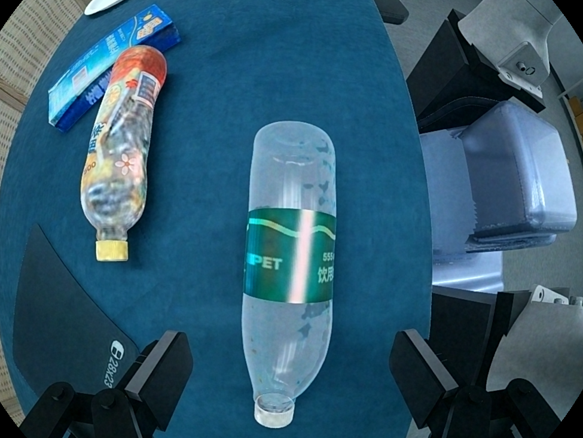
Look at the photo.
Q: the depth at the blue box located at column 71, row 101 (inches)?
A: 7.2in
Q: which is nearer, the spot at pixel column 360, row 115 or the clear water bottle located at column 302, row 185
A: the clear water bottle located at column 302, row 185
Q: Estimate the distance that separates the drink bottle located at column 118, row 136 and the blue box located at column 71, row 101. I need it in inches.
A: 6.7in
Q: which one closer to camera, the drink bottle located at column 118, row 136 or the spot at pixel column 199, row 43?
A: the drink bottle located at column 118, row 136
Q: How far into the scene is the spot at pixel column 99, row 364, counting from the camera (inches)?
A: 6.5in
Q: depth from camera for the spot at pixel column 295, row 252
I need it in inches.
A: 5.3in
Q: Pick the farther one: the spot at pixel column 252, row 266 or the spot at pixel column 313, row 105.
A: the spot at pixel column 313, row 105
